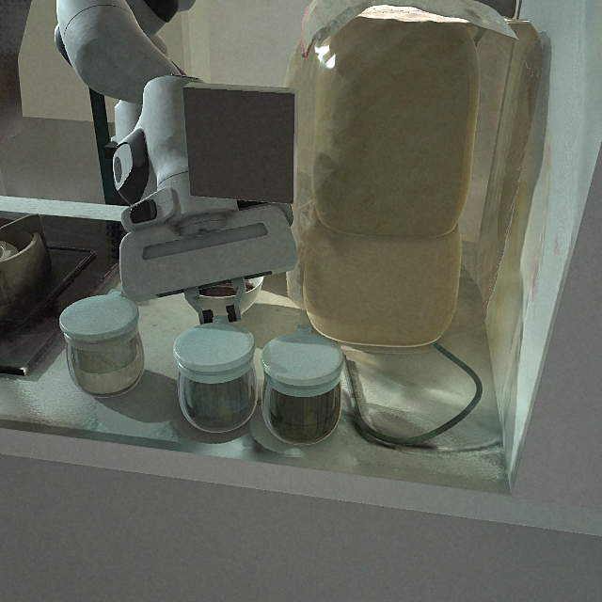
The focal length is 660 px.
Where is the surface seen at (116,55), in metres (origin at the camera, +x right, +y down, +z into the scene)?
(-0.250, -0.333, 0.891)

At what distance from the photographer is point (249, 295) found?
0.867 metres

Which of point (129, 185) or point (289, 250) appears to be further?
point (129, 185)

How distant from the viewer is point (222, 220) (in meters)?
0.742

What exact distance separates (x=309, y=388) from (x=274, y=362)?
4.6 centimetres

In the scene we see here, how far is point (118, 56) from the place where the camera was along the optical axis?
0.893 metres

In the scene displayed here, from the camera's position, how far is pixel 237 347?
683 mm

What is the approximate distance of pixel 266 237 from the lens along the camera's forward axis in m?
0.740

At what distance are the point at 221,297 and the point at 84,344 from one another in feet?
0.642

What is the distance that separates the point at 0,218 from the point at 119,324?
423 millimetres

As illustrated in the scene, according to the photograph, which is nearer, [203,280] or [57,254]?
[203,280]

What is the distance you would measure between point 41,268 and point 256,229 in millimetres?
386

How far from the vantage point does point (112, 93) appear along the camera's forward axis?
0.934 m

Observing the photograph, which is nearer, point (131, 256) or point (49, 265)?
point (131, 256)

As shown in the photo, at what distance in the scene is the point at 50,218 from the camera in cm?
116.2

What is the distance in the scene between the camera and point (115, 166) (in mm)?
822

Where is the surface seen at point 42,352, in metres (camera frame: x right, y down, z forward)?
(-0.323, 0.064, 0.825)

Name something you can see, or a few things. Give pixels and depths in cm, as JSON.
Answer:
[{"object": "clear teal-lidded jar", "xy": [230, 351], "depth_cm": 67.6}, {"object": "dark cord", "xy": [348, 374], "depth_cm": 79.2}, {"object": "seasoning jar", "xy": [97, 333], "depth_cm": 70.5}]
